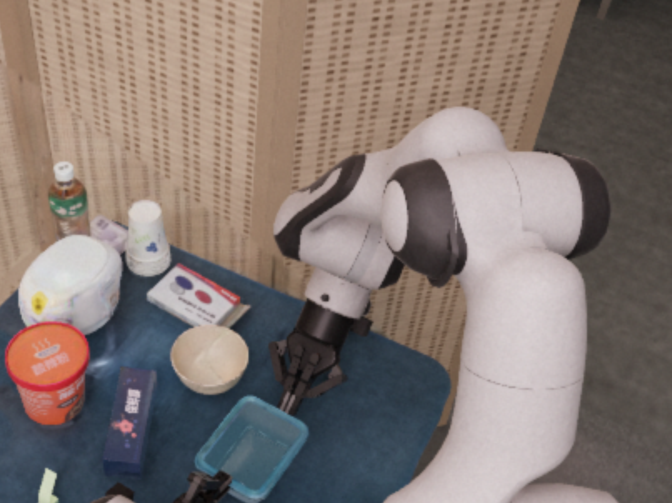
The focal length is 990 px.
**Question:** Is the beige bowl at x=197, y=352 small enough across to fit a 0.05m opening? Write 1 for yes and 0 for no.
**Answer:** 0

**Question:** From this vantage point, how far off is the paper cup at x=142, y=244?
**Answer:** Roughly 1.62m

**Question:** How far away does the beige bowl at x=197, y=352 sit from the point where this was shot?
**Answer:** Roughly 1.53m

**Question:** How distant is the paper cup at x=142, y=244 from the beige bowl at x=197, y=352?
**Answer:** Roughly 0.22m

